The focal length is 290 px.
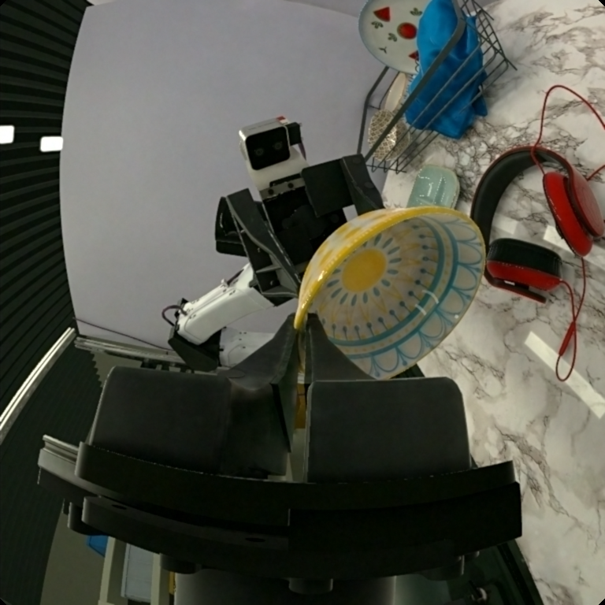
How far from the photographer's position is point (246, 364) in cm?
8.8

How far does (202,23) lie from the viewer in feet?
1.496

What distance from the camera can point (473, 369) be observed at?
1.166 ft

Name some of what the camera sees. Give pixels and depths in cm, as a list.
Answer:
- red headphone cable (562, 350): 21.2 cm
- dark wire dish rack (447, 50): 23.0 cm
- red headphones (535, 266): 20.7 cm

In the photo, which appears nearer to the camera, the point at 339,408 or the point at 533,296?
the point at 339,408

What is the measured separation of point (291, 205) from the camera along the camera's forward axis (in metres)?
0.280

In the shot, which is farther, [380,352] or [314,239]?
[314,239]

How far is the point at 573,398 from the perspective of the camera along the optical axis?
0.195m

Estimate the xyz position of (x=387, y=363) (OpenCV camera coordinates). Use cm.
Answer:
(5.8, 4.2, 19.2)

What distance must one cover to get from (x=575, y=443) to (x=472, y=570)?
0.237 meters

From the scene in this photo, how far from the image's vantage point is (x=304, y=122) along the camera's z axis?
62.9 cm

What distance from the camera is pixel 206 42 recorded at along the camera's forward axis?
489 millimetres

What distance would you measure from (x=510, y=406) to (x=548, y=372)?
0.226ft

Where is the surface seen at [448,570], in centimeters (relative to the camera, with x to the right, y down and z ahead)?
(2.0, 3.8, 2.5)

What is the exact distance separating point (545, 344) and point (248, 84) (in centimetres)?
77.3

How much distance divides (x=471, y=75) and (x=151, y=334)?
1.059 metres

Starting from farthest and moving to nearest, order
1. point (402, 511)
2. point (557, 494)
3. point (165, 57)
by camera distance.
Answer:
point (165, 57) → point (557, 494) → point (402, 511)

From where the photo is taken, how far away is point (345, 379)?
0.072 metres
